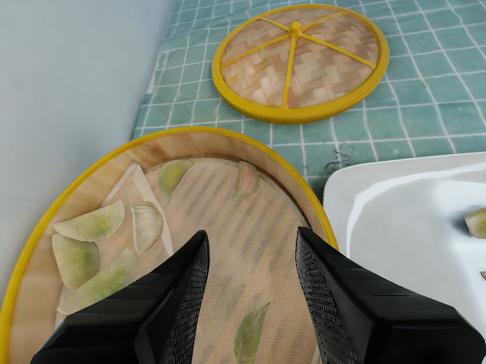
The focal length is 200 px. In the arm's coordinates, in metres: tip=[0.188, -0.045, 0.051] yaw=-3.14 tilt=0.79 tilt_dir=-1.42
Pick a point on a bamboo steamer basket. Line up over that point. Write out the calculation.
Bamboo steamer basket: pixel (35, 277)
Where the gripper would land: (261, 254)
Offset right in the picture ≈ -0.197 m
Offset up in the picture ≈ -0.014 m
Picture right, in the arm's axes = (cos(yaw), sin(yaw)) = (cos(-3.14), sin(-3.14)) = (-1.000, -0.002)
Picture up, in the arm's axes = (-sin(yaw), cos(yaw)) = (0.002, -1.000)
Move = offset right * picture right + offset up * picture up = -0.197 * (-1.000, -0.002) + (-0.014) * (0.002, -1.000) = (0.197, 0.014) m
New position = tip + move = (0.188, -0.045) + (0.197, 0.014) = (0.385, -0.031) m
Length of the move = sqrt(0.197^2 + 0.014^2) = 0.197 m
Already lined up (within 0.02 m)? 0.197 >= 0.02, so no
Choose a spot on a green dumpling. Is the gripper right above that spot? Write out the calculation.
Green dumpling: pixel (181, 167)
Where the gripper would land: (261, 254)
Offset right in the picture ≈ -0.082 m
Offset up in the picture ≈ 0.092 m
Picture right, in the arm's axes = (cos(yaw), sin(yaw)) = (cos(-3.14), sin(-3.14)) = (-1.000, -0.002)
Picture up, in the arm's axes = (-sin(yaw), cos(yaw)) = (0.002, -1.000)
Move = offset right * picture right + offset up * picture up = -0.082 * (-1.000, -0.002) + 0.092 * (0.002, -1.000) = (0.082, -0.092) m
New position = tip + move = (0.188, -0.045) + (0.082, -0.092) = (0.270, -0.137) m
Length of the move = sqrt(0.082^2 + (-0.092)^2) = 0.123 m
Lined up (within 0.02 m)? 0.123 >= 0.02, so no
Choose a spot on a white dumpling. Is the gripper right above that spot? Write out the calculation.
White dumpling: pixel (143, 218)
Where the gripper would land: (261, 254)
Offset right in the picture ≈ -0.106 m
Offset up in the picture ≈ 0.034 m
Picture right, in the arm's axes = (cos(yaw), sin(yaw)) = (cos(-3.14), sin(-3.14)) = (-1.000, -0.002)
Picture up, in the arm's axes = (-sin(yaw), cos(yaw)) = (0.002, -1.000)
Move = offset right * picture right + offset up * picture up = -0.106 * (-1.000, -0.002) + 0.034 * (0.002, -1.000) = (0.106, -0.034) m
New position = tip + move = (0.188, -0.045) + (0.106, -0.034) = (0.294, -0.079) m
Length of the move = sqrt(0.106^2 + (-0.034)^2) = 0.111 m
Lined up (within 0.02 m)? 0.111 >= 0.02, so no
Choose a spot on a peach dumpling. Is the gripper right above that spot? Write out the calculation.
Peach dumpling: pixel (245, 183)
Where the gripper would land: (261, 254)
Offset right in the picture ≈ -0.010 m
Offset up in the picture ≈ 0.064 m
Picture right, in the arm's axes = (cos(yaw), sin(yaw)) = (cos(-3.14), sin(-3.14)) = (-1.000, -0.002)
Picture up, in the arm's axes = (-sin(yaw), cos(yaw)) = (0.002, -1.000)
Move = offset right * picture right + offset up * picture up = -0.010 * (-1.000, -0.002) + 0.064 * (0.002, -1.000) = (0.010, -0.064) m
New position = tip + move = (0.188, -0.045) + (0.010, -0.064) = (0.198, -0.109) m
Length of the move = sqrt(0.010^2 + (-0.064)^2) = 0.065 m
Lined up (within 0.02 m)? 0.065 >= 0.02, so no
